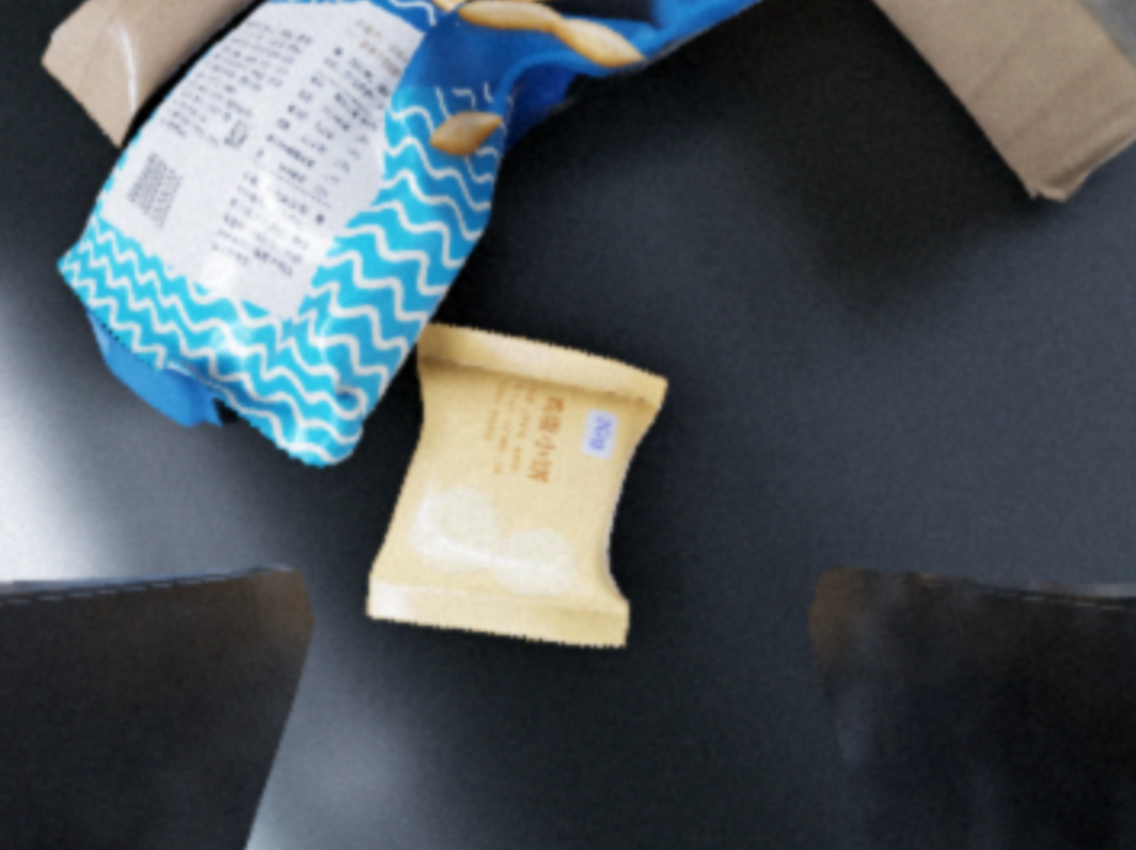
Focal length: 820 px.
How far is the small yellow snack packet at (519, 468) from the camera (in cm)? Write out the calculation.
Physical size: about 7.4 cm
Endpoints: (494, 631), (540, 343)
Apparent size = sqrt((540 - 494)^2 + (631 - 343)^2) = 292 px
Depth = focal length * physical size / apparent size = 820 * 7.4 / 292 = 20.8 cm
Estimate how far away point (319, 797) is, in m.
0.21
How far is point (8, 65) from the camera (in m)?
0.23
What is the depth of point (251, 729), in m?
0.09
